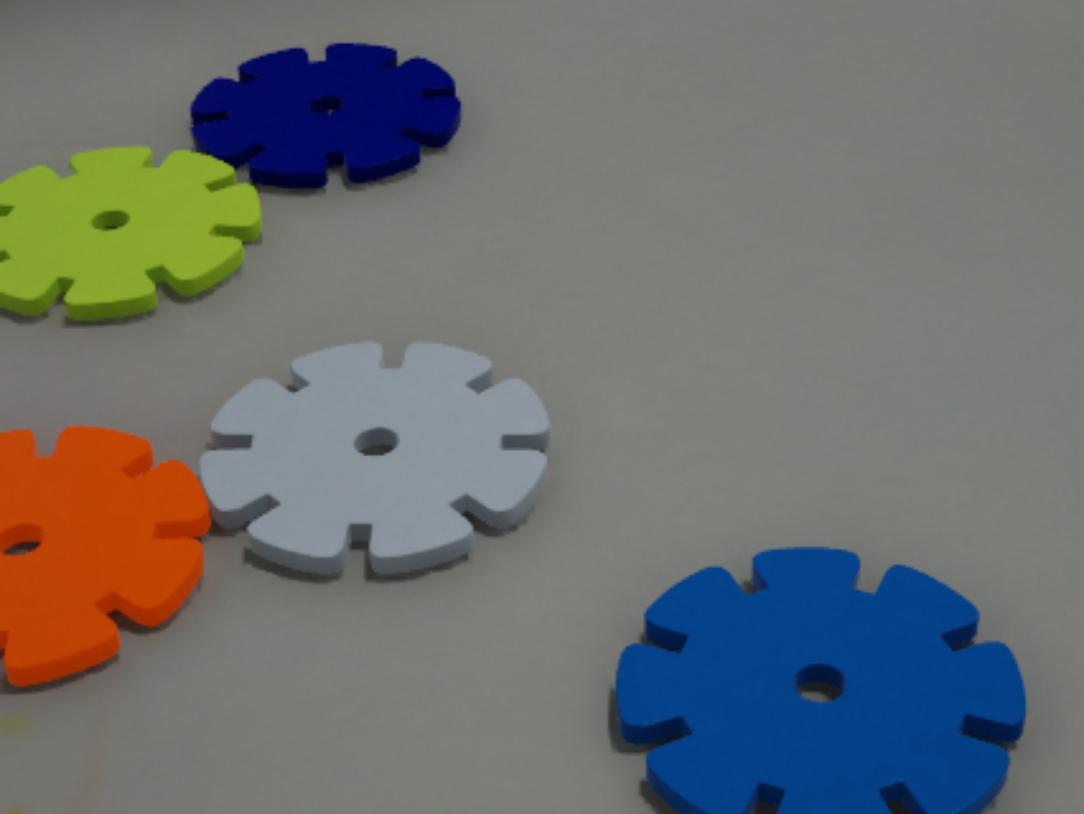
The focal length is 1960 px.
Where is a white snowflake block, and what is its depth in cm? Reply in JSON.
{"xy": [306, 441], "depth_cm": 18.6}
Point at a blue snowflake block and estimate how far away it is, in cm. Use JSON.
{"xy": [293, 151], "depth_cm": 23.2}
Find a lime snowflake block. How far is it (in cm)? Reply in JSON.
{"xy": [8, 255], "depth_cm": 21.4}
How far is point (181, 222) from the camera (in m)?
0.22
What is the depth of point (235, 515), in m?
0.18
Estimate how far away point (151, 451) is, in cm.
18.6
